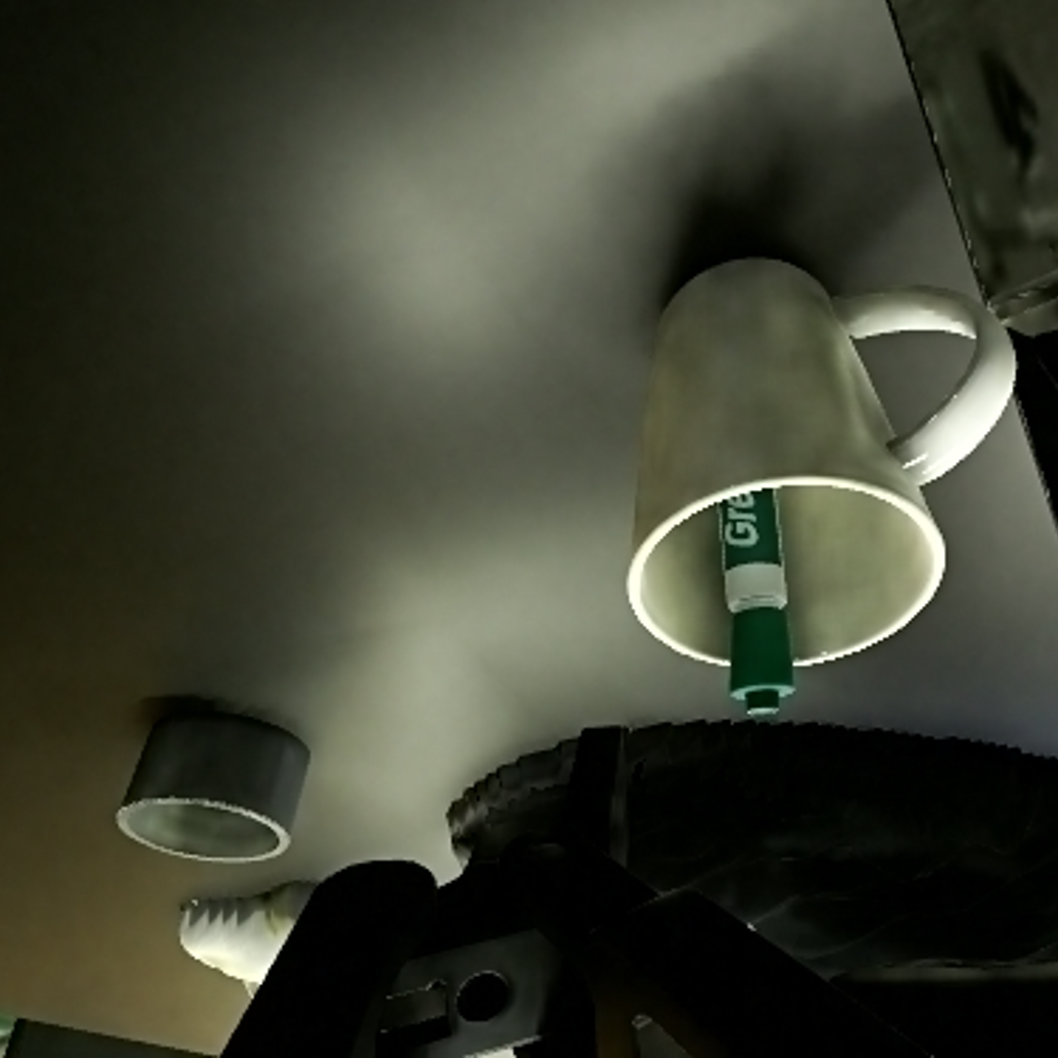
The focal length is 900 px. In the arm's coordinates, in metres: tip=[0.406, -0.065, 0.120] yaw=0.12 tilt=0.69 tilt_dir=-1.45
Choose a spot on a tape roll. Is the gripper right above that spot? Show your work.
Tape roll: at (235, 799)
Going straight down, the gripper lands at: (798, 480)
Gap right in the image: about -0.264 m
Gap up in the image: about -0.302 m
Image right, in the arm's axes = (cos(yaw), sin(yaw)) = (cos(0.12), sin(0.12)) = (0.993, 0.120)
Image up, in the arm's axes = (-sin(yaw), cos(yaw)) = (-0.120, 0.993)
Move = gap right * image right + gap up * image up = -0.264 * (0.993, 0.120) + (-0.302) * (-0.120, 0.993) = (-0.226, -0.332) m
New position = tip + move = (0.406, -0.065) + (-0.226, -0.332) = (0.180, -0.397) m
Distance to move = sqrt((-0.226)^2 + (-0.332)^2) = 0.402 m
Lined up (within 0.02 m)? 0.402 >= 0.02, so no
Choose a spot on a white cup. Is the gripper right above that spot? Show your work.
White cup: at (743, 424)
Going straight down, the gripper lands at: (798, 480)
Gap right in the image: about -0.011 m
Gap up in the image: about -0.001 m
Image right, in the arm's axes = (cos(yaw), sin(yaw)) = (cos(0.12), sin(0.12)) = (0.993, 0.120)
Image up, in the arm's axes = (-sin(yaw), cos(yaw)) = (-0.120, 0.993)
Move = gap right * image right + gap up * image up = -0.011 * (0.993, 0.120) + (-0.001) * (-0.120, 0.993) = (-0.011, -0.002) m
New position = tip + move = (0.406, -0.065) + (-0.011, -0.002) = (0.395, -0.067) m
Distance to move = sqrt((-0.011)^2 + (-0.002)^2) = 0.011 m
Lined up (within 0.02 m)? 0.011 < 0.02, so yes
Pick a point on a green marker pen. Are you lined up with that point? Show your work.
Green marker pen: at (740, 560)
Going straight down, the gripper lands at: (798, 480)
Gap right in the image: about -0.009 m
Gap up in the image: about -0.053 m
Image right, in the arm's axes = (cos(yaw), sin(yaw)) = (cos(0.12), sin(0.12)) = (0.993, 0.120)
Image up, in the arm's axes = (-sin(yaw), cos(yaw)) = (-0.120, 0.993)
Move = gap right * image right + gap up * image up = -0.009 * (0.993, 0.120) + (-0.053) * (-0.120, 0.993) = (-0.003, -0.054) m
New position = tip + move = (0.406, -0.065) + (-0.003, -0.054) = (0.403, -0.119) m
Distance to move = sqrt((-0.003)^2 + (-0.054)^2) = 0.054 m
Lined up (within 0.02 m)? 0.054 >= 0.02, so no
